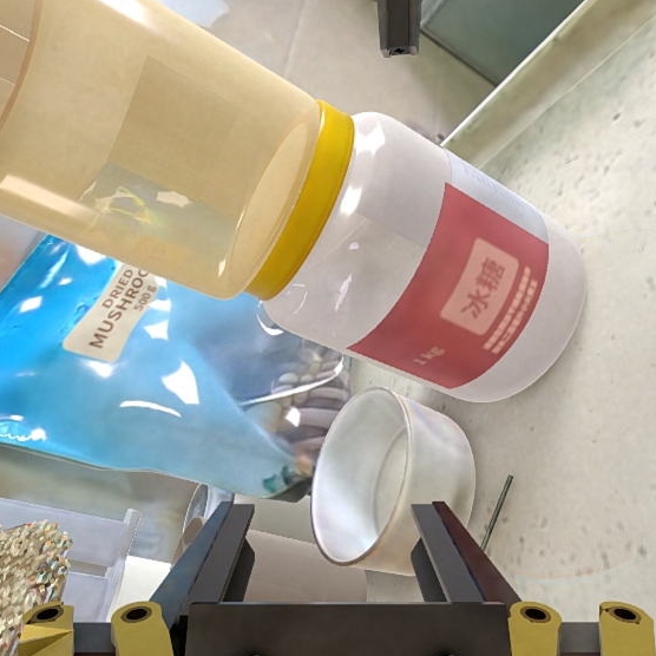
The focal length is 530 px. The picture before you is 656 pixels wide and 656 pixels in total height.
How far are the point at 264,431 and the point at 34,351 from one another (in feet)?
0.676

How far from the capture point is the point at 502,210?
0.952ft

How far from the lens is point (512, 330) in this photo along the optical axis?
0.295 m

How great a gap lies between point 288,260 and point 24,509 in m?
0.279

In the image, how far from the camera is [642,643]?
100 millimetres

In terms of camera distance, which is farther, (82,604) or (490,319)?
(82,604)

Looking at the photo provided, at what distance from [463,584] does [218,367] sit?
346 millimetres

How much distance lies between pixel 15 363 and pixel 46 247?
0.427ft

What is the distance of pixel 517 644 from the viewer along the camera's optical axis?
0.100m

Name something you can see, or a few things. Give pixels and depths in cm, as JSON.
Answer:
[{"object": "big jar", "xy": [447, 314], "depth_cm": 28.1}]

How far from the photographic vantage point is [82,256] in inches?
20.17

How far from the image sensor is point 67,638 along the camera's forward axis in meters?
0.102

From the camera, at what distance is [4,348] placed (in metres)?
0.446

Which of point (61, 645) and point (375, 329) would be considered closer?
point (61, 645)

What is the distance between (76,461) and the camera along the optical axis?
41.9 cm

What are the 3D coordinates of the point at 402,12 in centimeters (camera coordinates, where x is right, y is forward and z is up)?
(4.7, 32.9, 19.8)

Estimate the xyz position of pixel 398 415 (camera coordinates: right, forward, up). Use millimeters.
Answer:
(55, 415, -69)

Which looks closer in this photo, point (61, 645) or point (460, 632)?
point (460, 632)
